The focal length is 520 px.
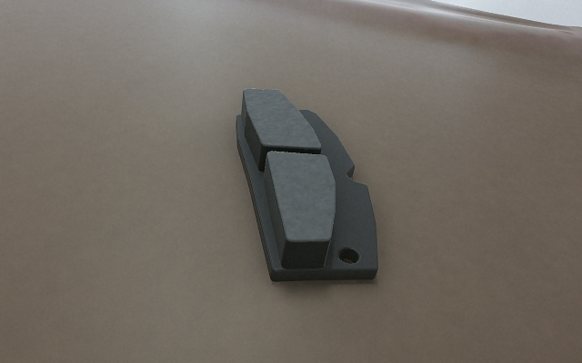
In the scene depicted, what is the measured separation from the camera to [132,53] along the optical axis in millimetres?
246

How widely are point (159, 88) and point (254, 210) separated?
0.087 m

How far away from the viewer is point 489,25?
0.328m

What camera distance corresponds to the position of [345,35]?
30.2cm

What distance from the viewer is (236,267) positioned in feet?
0.488

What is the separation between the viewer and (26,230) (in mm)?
149

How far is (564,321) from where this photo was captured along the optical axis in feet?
0.491

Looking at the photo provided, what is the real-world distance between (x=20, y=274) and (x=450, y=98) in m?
0.203

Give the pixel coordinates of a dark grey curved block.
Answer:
[289, 189]

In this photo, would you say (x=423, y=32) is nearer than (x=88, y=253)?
No

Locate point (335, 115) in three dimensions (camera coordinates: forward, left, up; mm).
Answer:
(226, -19, 29)

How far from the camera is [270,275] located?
0.146m

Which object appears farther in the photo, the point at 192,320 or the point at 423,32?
the point at 423,32

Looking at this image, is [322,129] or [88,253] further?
[322,129]

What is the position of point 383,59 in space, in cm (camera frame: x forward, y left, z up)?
(28.3, -5.1, 6.7)

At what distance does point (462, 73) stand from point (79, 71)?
0.639 feet

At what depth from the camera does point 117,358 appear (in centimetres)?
12.1

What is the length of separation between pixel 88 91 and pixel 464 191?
156 mm
